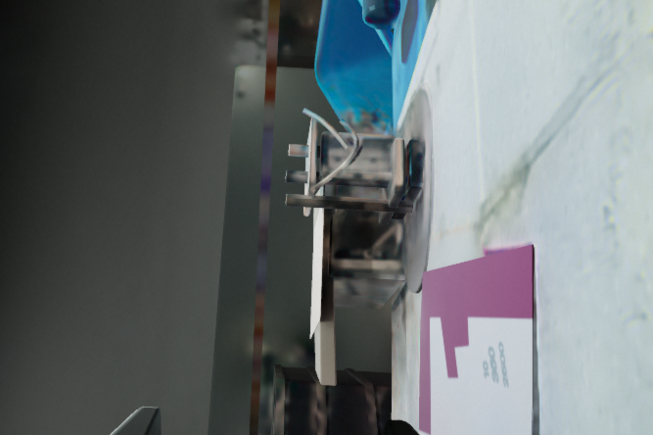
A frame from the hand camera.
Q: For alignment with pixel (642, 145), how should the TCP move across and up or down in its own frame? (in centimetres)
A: 19.4 centimetres right and 6.7 centimetres down
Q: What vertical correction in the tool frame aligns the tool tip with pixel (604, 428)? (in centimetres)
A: 23.0 centimetres down
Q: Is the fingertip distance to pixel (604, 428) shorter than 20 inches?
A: yes
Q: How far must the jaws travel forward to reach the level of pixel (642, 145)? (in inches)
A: 12.1 inches
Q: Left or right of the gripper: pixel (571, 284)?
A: right
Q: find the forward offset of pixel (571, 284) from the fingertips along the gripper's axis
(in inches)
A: 14.0 inches
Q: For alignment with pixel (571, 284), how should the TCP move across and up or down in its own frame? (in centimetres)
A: 19.0 centimetres right and 18.4 centimetres down
